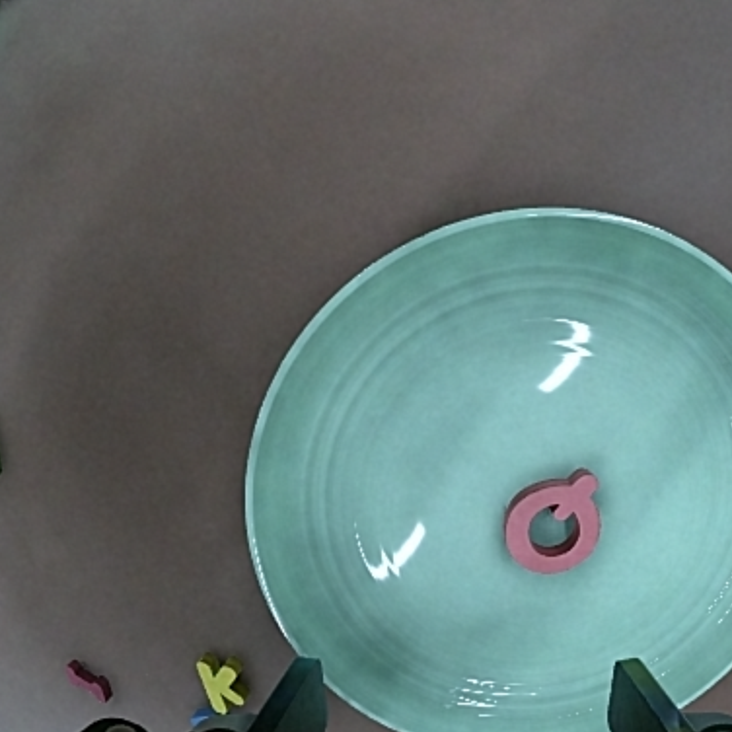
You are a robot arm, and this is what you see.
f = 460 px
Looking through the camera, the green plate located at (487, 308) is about 145 millimetres away.
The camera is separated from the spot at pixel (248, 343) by 168 millimetres.
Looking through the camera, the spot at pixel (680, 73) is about 129 millimetres away.
